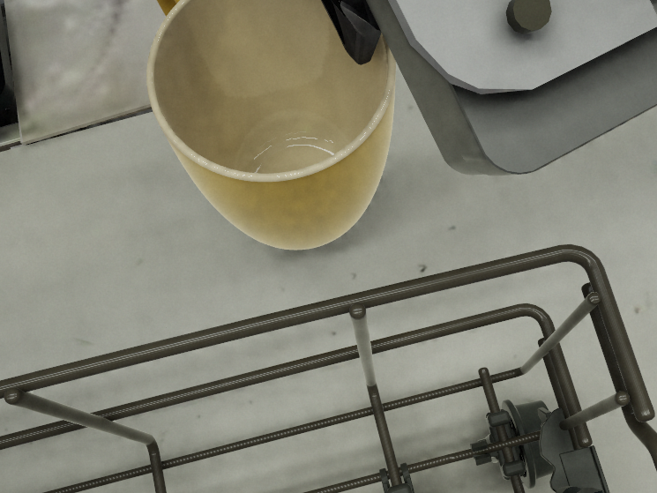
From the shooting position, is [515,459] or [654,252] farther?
[654,252]

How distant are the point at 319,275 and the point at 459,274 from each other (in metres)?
0.179

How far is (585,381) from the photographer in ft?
1.177

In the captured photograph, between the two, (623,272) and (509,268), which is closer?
(509,268)

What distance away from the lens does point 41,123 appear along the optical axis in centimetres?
41.3

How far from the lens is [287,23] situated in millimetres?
308

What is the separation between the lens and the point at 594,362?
36.1 centimetres

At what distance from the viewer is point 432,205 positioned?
389 millimetres

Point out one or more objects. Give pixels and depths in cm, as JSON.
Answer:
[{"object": "grey wire dish rack", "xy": [565, 442], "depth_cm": 27.1}]

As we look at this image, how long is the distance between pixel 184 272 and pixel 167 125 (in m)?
0.138

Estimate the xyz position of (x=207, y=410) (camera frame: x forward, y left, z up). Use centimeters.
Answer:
(36.9, 5.3, -7.2)

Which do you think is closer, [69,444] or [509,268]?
[509,268]

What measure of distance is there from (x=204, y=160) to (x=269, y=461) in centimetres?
15.8

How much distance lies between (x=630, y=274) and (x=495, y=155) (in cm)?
27.6

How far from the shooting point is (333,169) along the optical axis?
258 mm

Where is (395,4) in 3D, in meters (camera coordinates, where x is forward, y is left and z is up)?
(0.112, -0.009, 0.033)

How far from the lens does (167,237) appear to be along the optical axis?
0.395 meters

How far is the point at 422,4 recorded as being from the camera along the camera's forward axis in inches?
4.37
